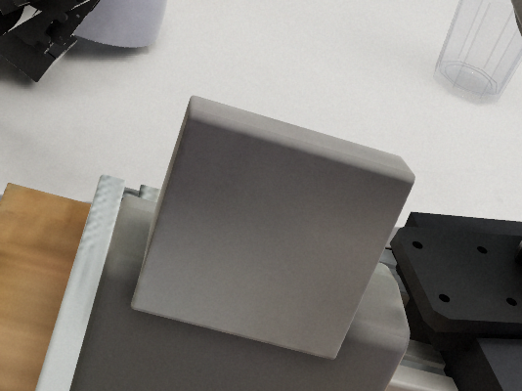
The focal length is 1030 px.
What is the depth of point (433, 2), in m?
1.13
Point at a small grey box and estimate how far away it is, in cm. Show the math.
Pixel: (261, 266)
Edges: (157, 200), (377, 265)
Span in pixels = √((377 − 157)² + (265 − 200)²) = 229 px
Actual span ≈ 6.1 cm
Distance = focal length × actual span / span in pixels = 1030 × 6.1 / 229 = 27.4 cm
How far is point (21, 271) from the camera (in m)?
0.56
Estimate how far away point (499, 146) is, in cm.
92.2
